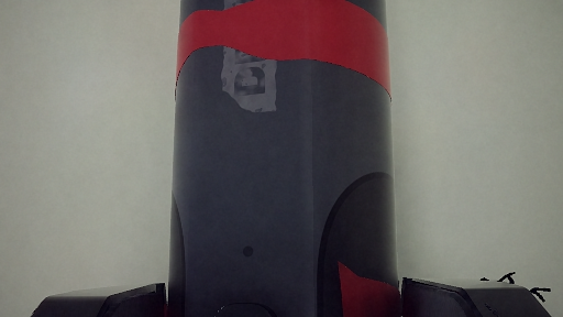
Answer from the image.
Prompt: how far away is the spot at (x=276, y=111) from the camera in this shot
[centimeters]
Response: 8.5 centimeters

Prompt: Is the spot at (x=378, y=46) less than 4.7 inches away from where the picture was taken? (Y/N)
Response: Y

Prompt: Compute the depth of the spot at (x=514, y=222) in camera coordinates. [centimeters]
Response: 14.4 centimeters

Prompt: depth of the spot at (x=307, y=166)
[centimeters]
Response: 8.2 centimeters

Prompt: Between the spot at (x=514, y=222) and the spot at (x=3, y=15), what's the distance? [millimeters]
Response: 171 millimeters

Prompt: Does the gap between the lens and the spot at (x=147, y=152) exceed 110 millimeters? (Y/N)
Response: Y

